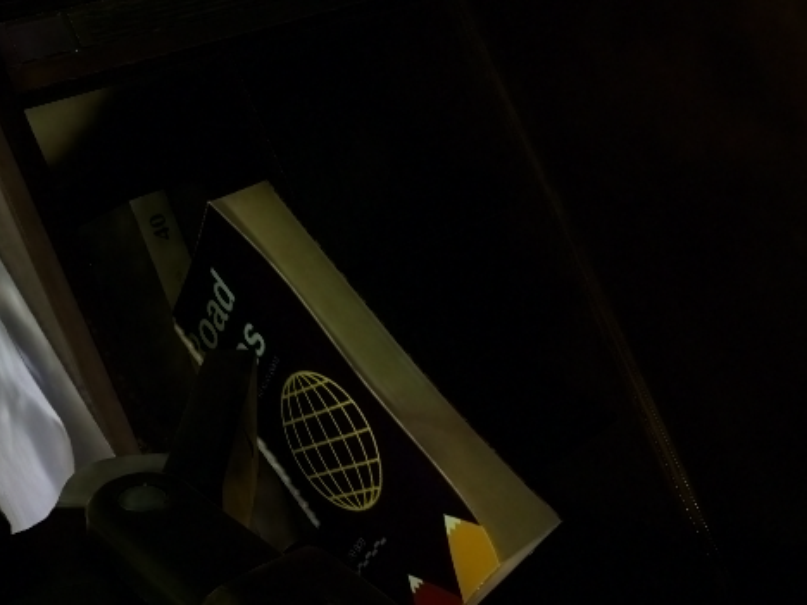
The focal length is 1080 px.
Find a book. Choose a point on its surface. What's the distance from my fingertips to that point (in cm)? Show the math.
Where the fingertips would meet: at (536, 380), depth ≈ 17.1 cm
Book: at (373, 431), depth ≈ 42.9 cm
Ahead = object depth − fingertip depth = 42.9 − 17.1 = 25.8 cm
Right of the fingertips ≈ -1.9 cm
Down from the fingertips ≈ 6.5 cm
Distance = √(ahead² + right² + down²) = √(25.8² + (-1.9)² + 6.5²) = 26.7 cm
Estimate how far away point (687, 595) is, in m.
0.551
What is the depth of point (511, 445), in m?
0.574
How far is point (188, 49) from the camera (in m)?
0.478
